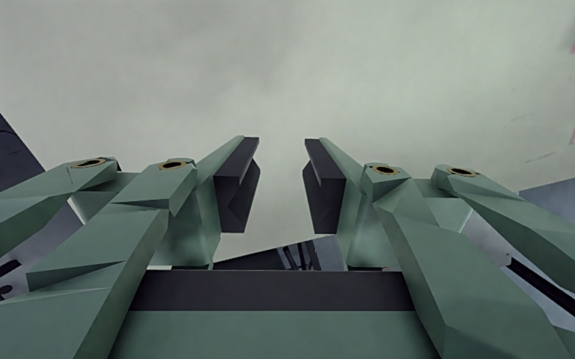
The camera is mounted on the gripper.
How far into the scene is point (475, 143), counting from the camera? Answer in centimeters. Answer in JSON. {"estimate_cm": 17.8}
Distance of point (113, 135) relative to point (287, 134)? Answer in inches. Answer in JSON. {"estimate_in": 6.5}
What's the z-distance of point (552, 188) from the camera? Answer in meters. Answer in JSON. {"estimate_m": 1.007}
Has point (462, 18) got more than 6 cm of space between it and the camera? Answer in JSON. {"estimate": true}
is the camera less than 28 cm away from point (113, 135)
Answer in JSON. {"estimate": true}
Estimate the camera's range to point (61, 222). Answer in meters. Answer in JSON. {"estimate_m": 1.097}
